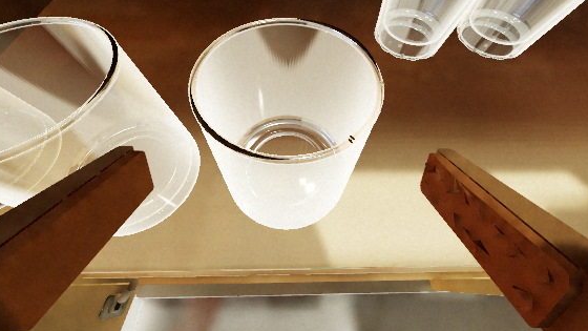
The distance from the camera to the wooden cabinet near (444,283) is 0.394 m.
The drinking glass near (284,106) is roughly 0.066 m across.
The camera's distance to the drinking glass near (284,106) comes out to 0.160 m.
